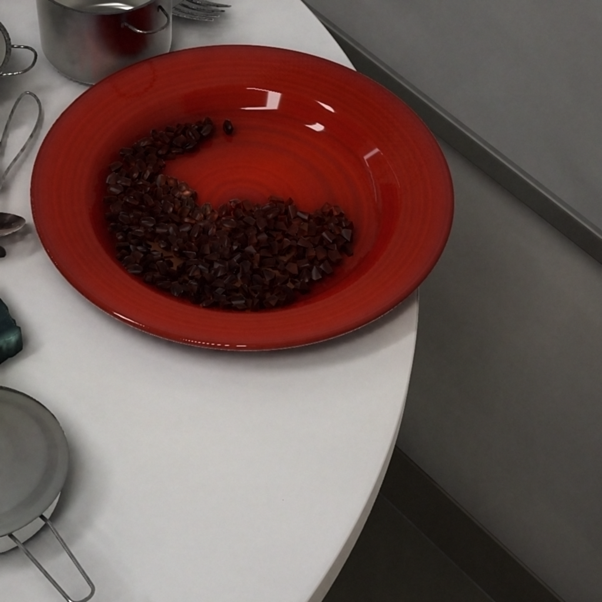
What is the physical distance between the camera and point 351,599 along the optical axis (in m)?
1.644

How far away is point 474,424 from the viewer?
1.506 m

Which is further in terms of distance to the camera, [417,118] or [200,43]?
[200,43]

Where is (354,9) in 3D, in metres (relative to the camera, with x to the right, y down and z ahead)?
(0.044, -0.241, 1.314)

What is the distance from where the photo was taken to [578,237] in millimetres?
1224

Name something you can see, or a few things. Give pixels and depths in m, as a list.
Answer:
- steel pan (34, 525): 0.824 m
- beans (181, 200): 0.988 m

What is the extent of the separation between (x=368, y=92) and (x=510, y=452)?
0.543 metres

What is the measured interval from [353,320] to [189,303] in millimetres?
97

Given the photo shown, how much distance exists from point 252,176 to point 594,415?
18.65 inches

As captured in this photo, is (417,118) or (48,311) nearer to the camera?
(48,311)

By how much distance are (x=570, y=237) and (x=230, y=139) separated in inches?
12.90

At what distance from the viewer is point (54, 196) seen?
3.169ft

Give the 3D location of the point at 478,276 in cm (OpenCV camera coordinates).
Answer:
(15.4, -2.2, 138.0)

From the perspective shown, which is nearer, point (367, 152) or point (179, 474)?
point (179, 474)

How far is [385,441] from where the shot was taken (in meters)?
0.887

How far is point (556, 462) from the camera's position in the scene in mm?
1430

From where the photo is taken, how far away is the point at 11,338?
2.944 ft

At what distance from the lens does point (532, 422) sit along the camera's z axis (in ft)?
4.684
